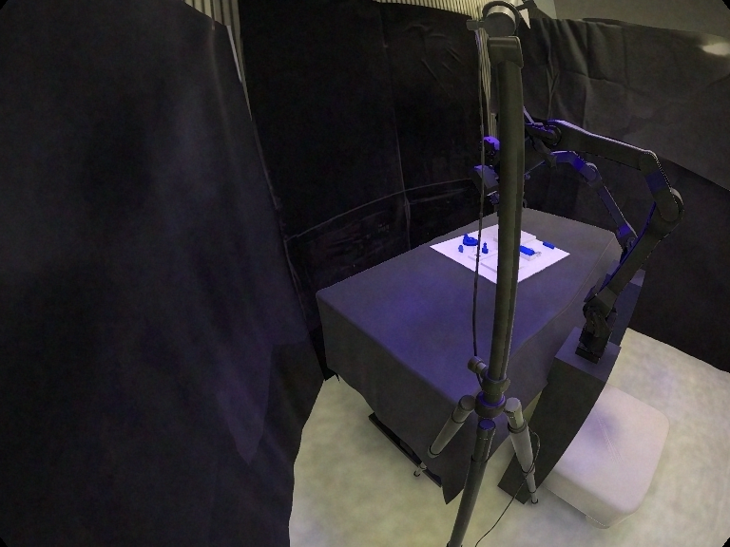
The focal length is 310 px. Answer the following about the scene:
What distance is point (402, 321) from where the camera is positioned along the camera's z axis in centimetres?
79.1

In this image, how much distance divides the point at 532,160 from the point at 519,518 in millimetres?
1187

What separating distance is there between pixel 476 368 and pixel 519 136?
11.47 inches

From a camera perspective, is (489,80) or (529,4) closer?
(529,4)

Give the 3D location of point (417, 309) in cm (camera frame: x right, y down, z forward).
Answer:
(14.3, 9.7, 82.9)

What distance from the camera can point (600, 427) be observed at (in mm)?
832

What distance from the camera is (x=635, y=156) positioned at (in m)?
0.353

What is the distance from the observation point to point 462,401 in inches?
15.07

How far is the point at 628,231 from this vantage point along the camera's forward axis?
739 millimetres

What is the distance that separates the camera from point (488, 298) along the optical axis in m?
0.823

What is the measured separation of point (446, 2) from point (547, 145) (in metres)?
1.886

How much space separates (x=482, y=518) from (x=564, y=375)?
2.362 ft

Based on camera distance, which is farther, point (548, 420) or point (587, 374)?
point (548, 420)

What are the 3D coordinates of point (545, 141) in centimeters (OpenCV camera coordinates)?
(33.9, -24.8, 47.9)

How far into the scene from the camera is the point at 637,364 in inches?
48.97

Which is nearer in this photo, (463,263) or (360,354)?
(360,354)

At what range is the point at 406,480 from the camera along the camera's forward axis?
41.22 inches
